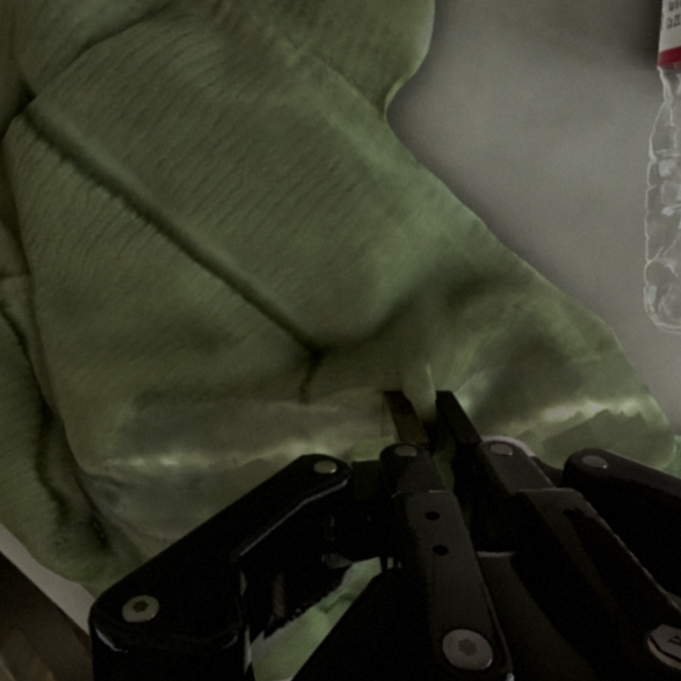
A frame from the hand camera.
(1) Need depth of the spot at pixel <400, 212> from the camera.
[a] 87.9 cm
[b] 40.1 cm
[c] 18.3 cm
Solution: c
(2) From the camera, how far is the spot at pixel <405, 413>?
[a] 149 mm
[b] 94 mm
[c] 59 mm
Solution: a
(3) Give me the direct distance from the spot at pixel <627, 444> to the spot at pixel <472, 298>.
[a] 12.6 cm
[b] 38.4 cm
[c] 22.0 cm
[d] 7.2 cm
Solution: d
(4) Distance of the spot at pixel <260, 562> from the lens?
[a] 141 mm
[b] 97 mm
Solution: b
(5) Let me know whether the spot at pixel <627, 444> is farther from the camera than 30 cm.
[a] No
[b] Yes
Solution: a
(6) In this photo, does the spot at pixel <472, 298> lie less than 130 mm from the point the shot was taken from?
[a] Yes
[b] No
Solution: b
